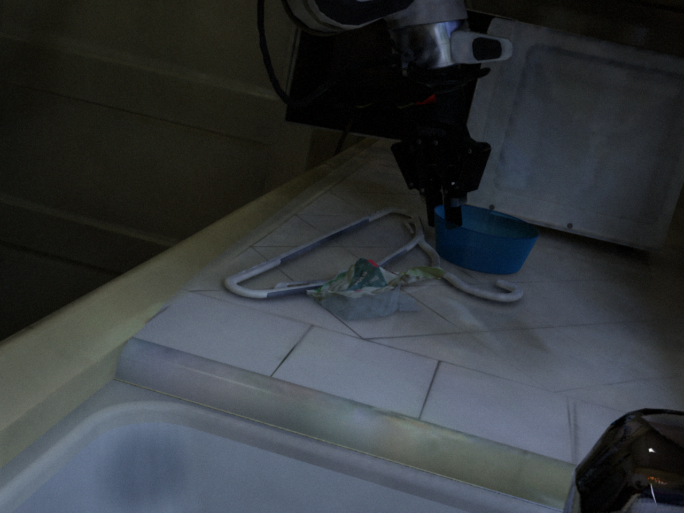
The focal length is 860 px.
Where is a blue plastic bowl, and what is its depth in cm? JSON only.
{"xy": [474, 249], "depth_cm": 90.3}
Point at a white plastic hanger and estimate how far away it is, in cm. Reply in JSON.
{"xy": [231, 284], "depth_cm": 72.9}
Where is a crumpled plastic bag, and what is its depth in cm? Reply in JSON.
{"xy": [370, 300], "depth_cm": 71.5}
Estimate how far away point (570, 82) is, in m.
1.072
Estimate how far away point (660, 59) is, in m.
1.047
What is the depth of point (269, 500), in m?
0.578
